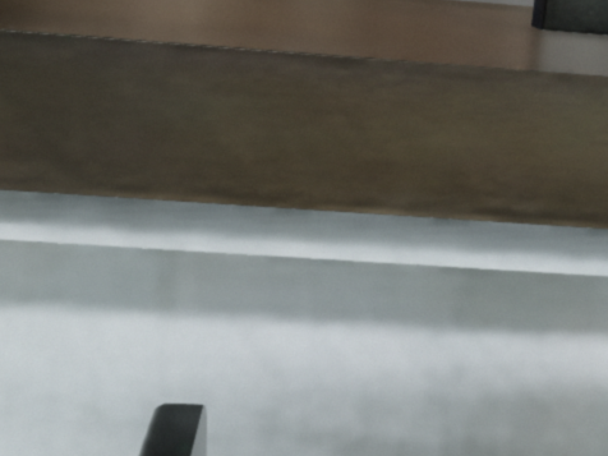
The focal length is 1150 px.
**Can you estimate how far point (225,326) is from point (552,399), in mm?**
Roughly 78 millimeters.

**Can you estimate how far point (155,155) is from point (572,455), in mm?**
Roughly 167 millimeters.

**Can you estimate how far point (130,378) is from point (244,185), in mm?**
Roughly 132 millimeters.

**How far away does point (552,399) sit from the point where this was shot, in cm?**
Roughly 26.8 centimeters.

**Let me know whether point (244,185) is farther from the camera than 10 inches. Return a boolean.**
False

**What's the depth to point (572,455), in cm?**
Roughly 27.2 centimeters.

